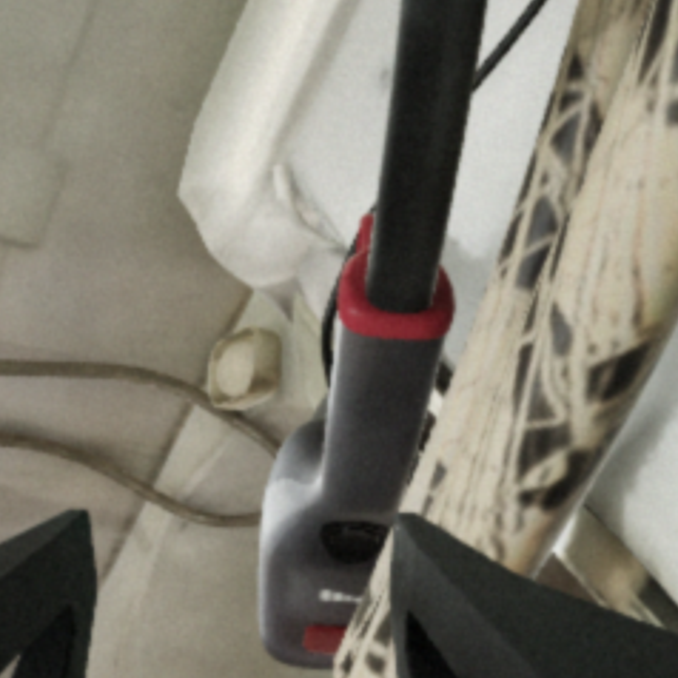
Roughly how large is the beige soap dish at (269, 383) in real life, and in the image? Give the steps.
Actual size: about 6.9 cm
Edge pixels: (244, 324), (244, 409)
Size in pixels = 409 - 324 = 85 px
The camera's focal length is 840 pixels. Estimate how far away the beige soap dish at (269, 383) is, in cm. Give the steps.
Depth = focal length * actual size / size in pixels = 840 * 6.9 / 85 = 68.2 cm
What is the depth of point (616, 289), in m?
0.217
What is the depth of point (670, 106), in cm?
20.8
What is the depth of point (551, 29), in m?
0.303
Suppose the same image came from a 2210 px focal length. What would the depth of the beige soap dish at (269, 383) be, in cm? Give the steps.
Depth = focal length * actual size / size in pixels = 2210 * 6.9 / 85 = 179.4 cm
